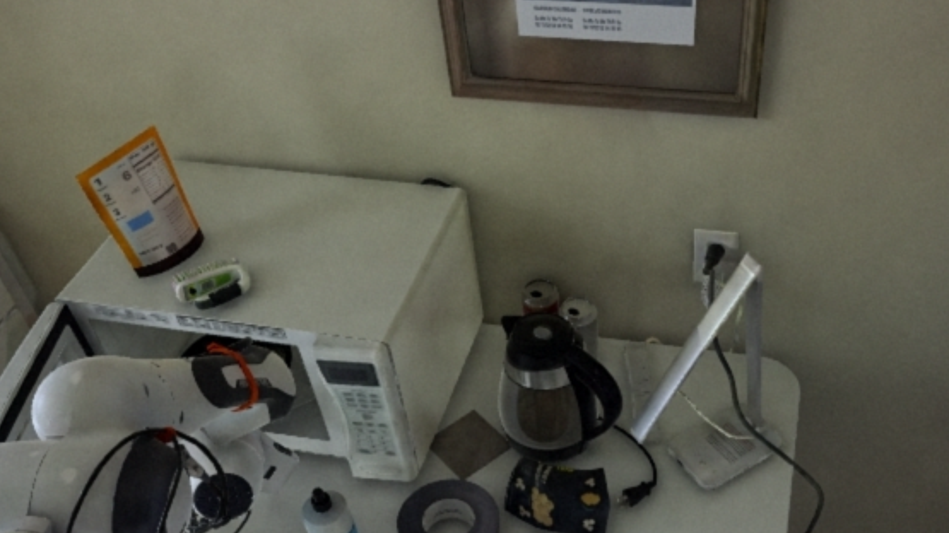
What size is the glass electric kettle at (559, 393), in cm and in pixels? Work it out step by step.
Real size: about 23.6 cm
Endpoints: (559, 316), (559, 459)
Size in the image = 459 - 316 = 143 px
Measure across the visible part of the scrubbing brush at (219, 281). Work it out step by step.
Real size: about 10.2 cm
Endpoints: (177, 295), (247, 273)
Size in the image = sqrt((247 - 177)^2 + (295 - 273)^2) = 73 px
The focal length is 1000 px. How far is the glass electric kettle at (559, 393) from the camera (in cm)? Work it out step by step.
Depth = focal length * real size / size in the image = 1000 * 23.6 / 143 = 165.0 cm
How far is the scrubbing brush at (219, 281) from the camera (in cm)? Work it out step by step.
Depth = focal length * real size / size in the image = 1000 * 10.2 / 73 = 139.7 cm
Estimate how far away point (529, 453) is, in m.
1.601
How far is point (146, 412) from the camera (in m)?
0.937
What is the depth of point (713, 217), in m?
1.597
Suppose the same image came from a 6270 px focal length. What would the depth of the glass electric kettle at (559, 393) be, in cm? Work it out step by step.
Depth = focal length * real size / size in the image = 6270 * 23.6 / 143 = 1034.8 cm
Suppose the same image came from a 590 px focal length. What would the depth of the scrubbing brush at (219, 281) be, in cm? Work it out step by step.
Depth = focal length * real size / size in the image = 590 * 10.2 / 73 = 82.4 cm
